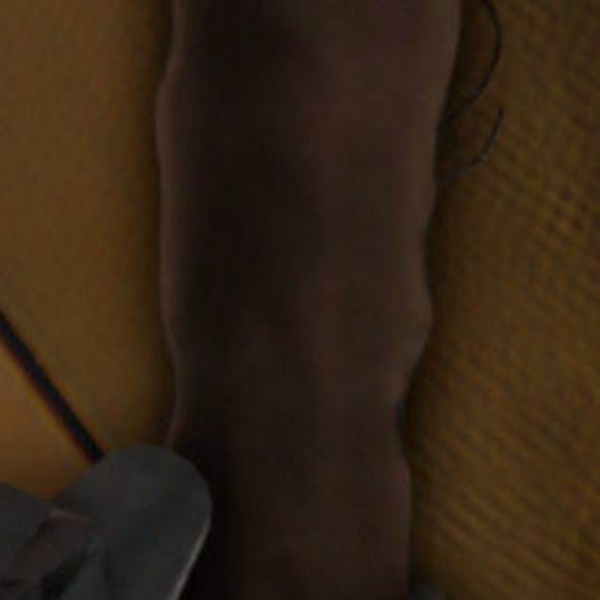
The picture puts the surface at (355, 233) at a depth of 87 millimetres.
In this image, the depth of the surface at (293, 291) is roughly 88 millimetres.
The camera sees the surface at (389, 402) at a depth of 90 millimetres.
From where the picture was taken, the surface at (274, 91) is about 86 millimetres away.
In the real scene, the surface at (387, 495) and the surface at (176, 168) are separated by 36 millimetres, point to point.
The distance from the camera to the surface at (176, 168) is 87 millimetres.
